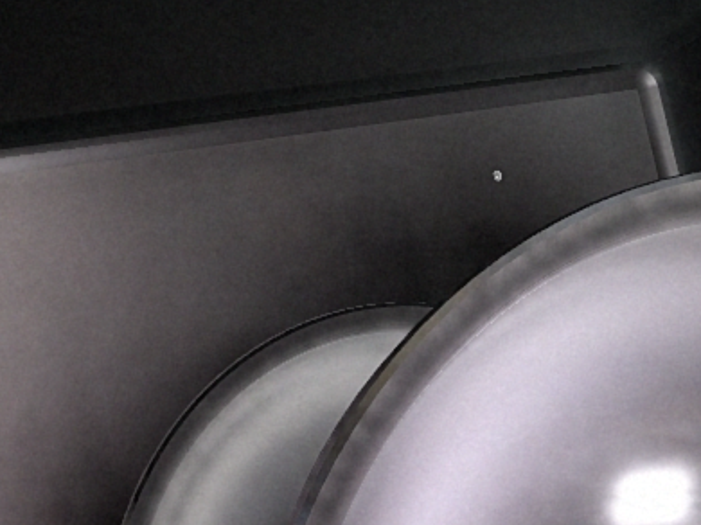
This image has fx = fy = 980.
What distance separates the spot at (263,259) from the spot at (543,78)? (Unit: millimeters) 95 millimeters
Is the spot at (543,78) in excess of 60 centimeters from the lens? no
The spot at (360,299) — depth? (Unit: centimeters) 25 centimeters
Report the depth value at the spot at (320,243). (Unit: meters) 0.25 meters
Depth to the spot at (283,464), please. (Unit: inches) 9 inches
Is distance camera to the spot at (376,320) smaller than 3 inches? no
